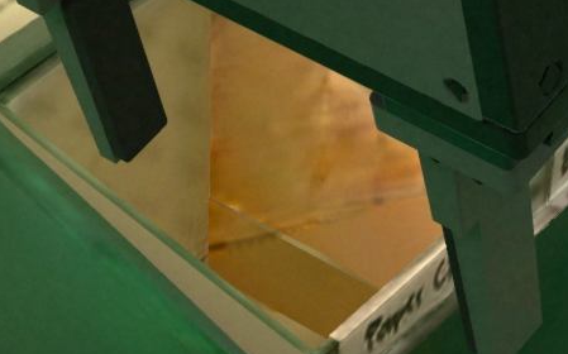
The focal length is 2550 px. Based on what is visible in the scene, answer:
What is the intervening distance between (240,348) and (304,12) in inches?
7.55

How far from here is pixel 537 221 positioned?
59.4 centimetres

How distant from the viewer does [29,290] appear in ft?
1.91

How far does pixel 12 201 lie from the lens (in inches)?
22.39

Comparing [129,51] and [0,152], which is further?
[0,152]

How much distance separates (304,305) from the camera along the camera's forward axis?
2.137 feet

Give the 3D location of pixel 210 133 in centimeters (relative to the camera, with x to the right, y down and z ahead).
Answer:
(-1.8, -1.1, 64.1)

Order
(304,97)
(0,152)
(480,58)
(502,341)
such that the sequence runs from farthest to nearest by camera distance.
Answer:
(304,97) > (0,152) > (502,341) > (480,58)

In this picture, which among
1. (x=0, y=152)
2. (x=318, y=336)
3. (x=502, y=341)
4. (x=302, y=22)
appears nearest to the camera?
(x=302, y=22)

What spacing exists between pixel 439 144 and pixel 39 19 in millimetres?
222

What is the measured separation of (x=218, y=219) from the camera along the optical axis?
2.152 ft

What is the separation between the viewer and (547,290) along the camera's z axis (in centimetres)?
61.1

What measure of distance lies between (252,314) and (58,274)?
55 mm

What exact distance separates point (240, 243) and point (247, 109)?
4.4 centimetres

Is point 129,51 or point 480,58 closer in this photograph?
point 480,58

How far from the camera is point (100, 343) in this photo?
57.6cm

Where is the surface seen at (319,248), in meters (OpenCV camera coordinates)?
(0.009, 0.018, 0.638)

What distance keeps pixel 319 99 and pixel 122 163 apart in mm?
50

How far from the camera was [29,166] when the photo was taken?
55.7 cm

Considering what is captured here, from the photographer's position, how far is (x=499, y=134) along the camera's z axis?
0.35 meters

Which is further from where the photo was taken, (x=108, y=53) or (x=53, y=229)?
(x=53, y=229)

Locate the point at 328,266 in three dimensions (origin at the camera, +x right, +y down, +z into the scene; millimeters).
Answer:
(11, 22, 636)

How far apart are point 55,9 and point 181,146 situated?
0.571 feet
